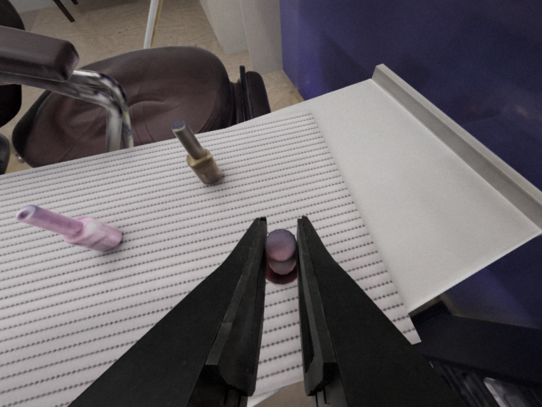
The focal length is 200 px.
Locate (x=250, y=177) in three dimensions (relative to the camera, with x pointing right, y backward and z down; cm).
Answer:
(-2.1, -24.1, -3.1)

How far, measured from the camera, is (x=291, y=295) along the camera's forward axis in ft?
0.578

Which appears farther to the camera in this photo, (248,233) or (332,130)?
(332,130)

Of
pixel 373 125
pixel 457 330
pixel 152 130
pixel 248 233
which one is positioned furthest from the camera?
pixel 457 330

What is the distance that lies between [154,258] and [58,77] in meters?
0.206

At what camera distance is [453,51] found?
0.445m

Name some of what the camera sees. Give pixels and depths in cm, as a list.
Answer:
- nail polish bottle [208,177]: 22.9 cm

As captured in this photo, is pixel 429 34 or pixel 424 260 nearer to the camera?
pixel 424 260

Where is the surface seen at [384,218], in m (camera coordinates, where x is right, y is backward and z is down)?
(0.127, -0.201, 0.016)

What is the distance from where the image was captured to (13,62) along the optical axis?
8.09 inches

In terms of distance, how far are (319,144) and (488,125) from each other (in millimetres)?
512

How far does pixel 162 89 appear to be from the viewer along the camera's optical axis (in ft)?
1.731

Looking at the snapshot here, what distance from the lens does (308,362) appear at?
7.2 centimetres

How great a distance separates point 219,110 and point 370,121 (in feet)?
1.181

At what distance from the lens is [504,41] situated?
35.7 centimetres

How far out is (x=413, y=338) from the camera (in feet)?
0.488

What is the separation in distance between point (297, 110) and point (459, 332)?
0.782 metres

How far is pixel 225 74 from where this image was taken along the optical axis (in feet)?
1.813
